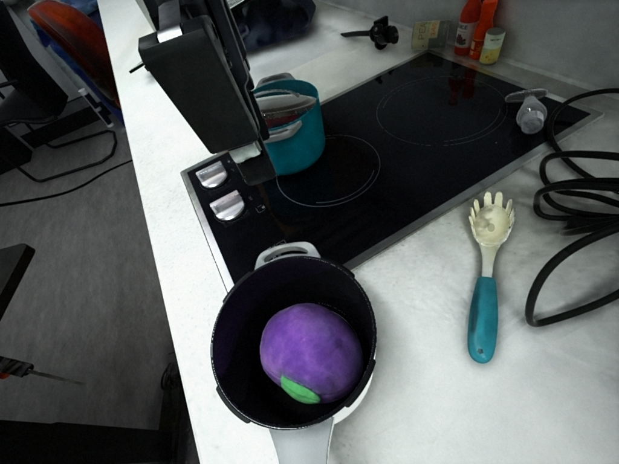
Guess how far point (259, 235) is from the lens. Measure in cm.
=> ~34.7 centimetres
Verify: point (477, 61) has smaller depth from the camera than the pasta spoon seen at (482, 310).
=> no
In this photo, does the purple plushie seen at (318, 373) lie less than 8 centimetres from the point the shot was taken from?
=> no
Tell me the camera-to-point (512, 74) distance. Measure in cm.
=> ~44.3 centimetres
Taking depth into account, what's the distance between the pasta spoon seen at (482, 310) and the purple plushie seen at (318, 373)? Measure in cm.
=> ~14.7 centimetres
